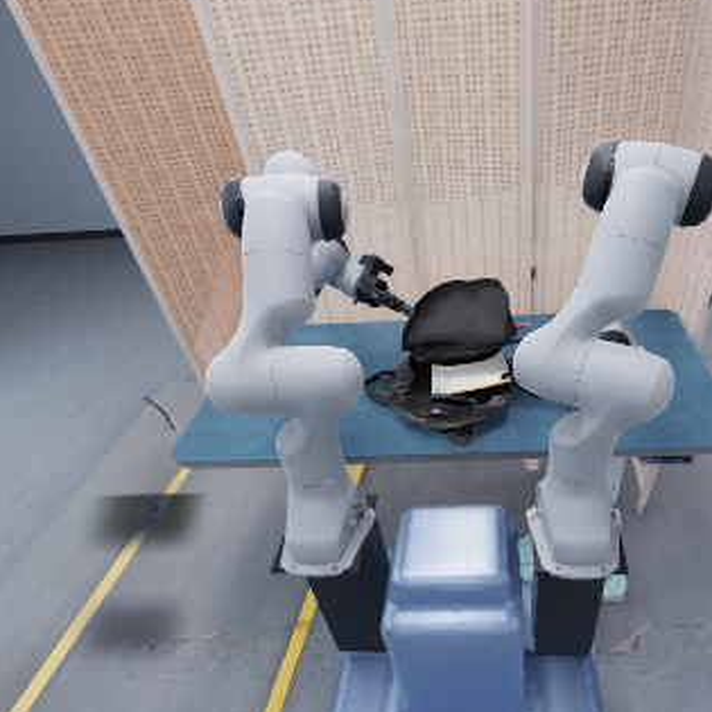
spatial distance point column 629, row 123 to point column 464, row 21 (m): 0.54
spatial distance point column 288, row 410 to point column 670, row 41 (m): 1.51
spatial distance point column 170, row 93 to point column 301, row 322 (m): 1.33
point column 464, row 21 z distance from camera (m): 1.52
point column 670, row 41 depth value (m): 1.51
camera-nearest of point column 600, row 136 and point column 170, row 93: point column 600, row 136
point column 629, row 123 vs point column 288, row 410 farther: point column 629, row 123
